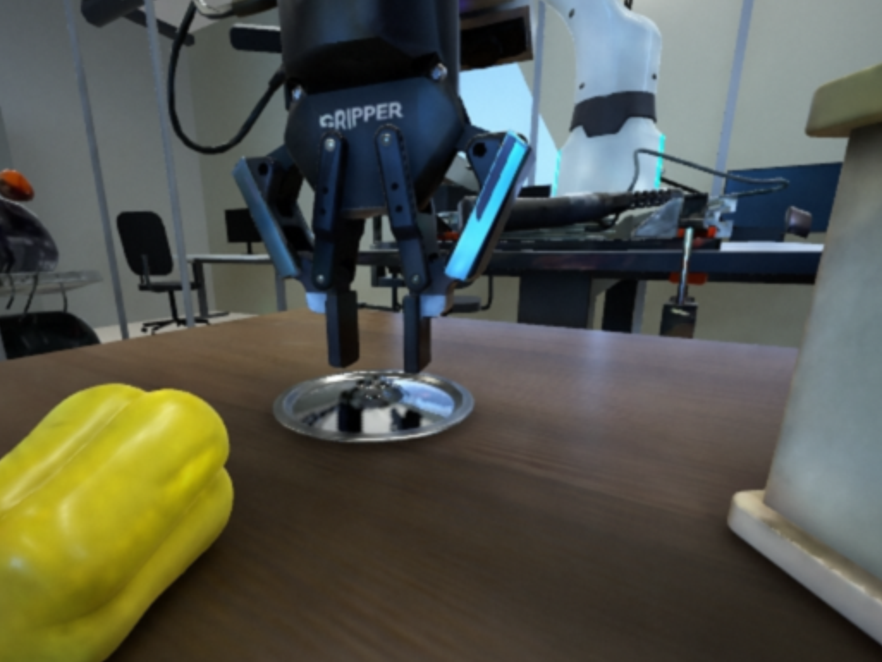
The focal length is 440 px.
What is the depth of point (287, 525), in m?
0.129
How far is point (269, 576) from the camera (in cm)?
10.9
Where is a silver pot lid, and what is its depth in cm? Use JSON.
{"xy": [418, 399], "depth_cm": 21.8}
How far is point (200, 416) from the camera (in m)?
0.108
